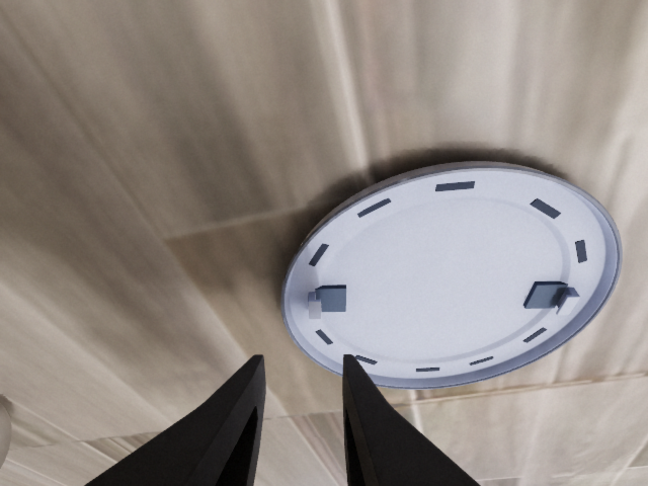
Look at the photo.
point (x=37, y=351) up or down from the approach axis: Down
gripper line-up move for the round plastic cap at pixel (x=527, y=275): 3.0 inches to the right, 0.8 inches up
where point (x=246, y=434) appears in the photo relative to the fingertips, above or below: Below
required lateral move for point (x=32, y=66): Left
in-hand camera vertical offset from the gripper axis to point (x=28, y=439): 4.6 inches down
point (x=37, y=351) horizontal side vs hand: Left
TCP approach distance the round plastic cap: 0.9 inches
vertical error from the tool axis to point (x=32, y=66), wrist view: 3.4 inches up
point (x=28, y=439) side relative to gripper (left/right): Left
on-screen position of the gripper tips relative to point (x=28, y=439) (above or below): Above
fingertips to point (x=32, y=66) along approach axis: 0.2 inches
